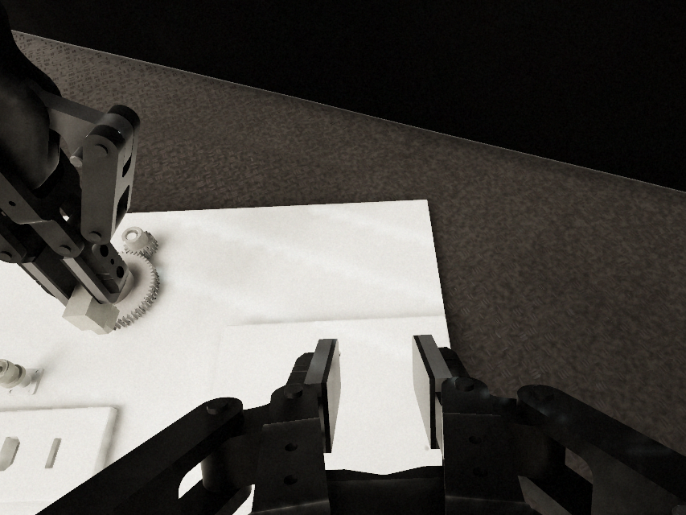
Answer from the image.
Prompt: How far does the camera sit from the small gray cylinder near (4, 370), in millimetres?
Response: I'd say 266 mm.

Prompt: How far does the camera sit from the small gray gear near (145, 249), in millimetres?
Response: I'd say 326 mm.

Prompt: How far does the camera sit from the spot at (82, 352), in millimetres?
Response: I'd say 296 mm.

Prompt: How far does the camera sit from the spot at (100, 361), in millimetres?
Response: I'd say 291 mm.

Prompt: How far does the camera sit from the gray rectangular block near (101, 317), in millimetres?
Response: I'd say 229 mm.

